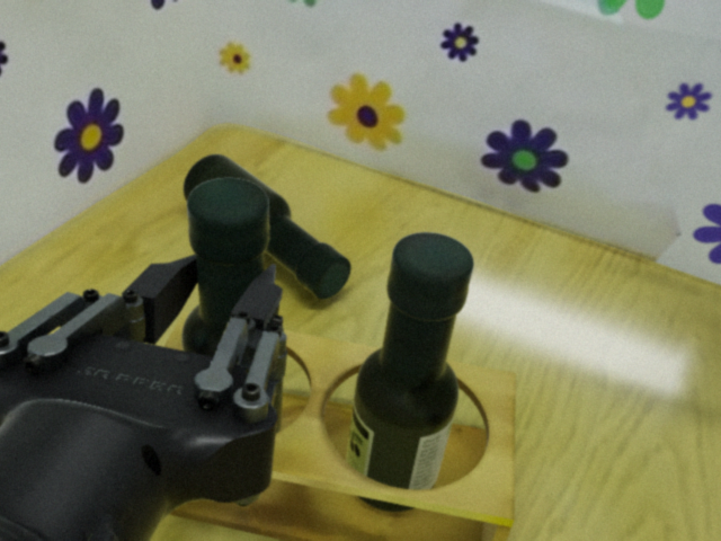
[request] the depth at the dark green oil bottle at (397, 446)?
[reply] Its depth is about 31.9cm.
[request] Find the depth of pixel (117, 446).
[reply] 17.3cm from the camera.
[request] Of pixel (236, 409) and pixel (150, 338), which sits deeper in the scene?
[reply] Pixel (150, 338) is deeper.
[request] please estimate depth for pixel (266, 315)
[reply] The camera is 25.9cm from pixel (266, 315).
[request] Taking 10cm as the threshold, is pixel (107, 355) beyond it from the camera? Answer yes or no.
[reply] yes
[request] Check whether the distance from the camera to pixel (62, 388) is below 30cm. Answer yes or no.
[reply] yes
